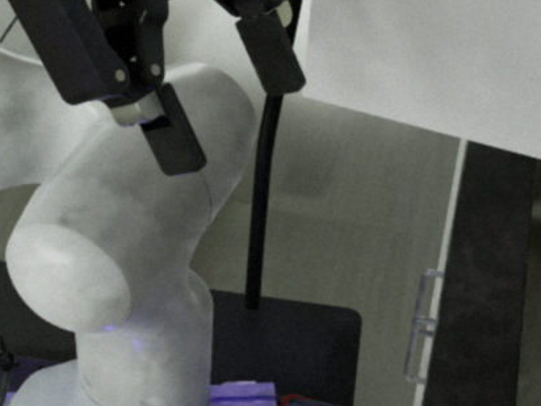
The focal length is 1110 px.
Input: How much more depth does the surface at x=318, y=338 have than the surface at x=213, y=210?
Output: around 446 millimeters
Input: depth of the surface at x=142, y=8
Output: around 428 millimeters
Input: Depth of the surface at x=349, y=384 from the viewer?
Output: around 1207 millimeters
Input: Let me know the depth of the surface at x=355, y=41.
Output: around 570 millimeters
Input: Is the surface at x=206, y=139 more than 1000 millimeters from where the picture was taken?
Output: no
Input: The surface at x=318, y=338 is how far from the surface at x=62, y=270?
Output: around 587 millimeters
